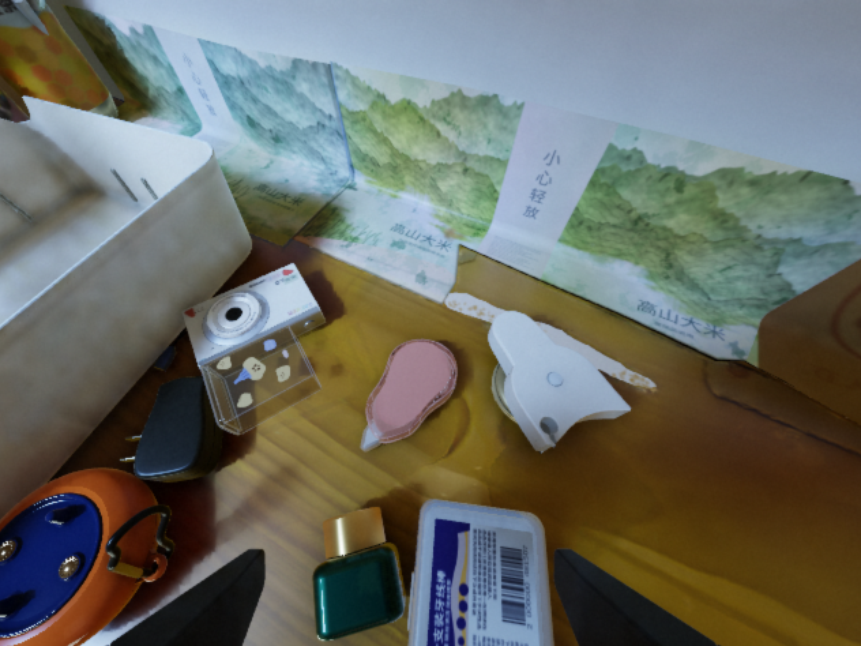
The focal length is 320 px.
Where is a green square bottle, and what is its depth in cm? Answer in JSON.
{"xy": [378, 598], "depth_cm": 13.8}
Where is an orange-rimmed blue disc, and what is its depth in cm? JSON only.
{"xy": [82, 573], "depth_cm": 14.9}
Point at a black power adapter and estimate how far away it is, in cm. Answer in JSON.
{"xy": [176, 413], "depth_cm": 19.7}
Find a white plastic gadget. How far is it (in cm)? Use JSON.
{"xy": [541, 400], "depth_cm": 18.3}
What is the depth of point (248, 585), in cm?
7.9
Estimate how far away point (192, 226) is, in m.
0.226
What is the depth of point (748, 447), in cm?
20.3
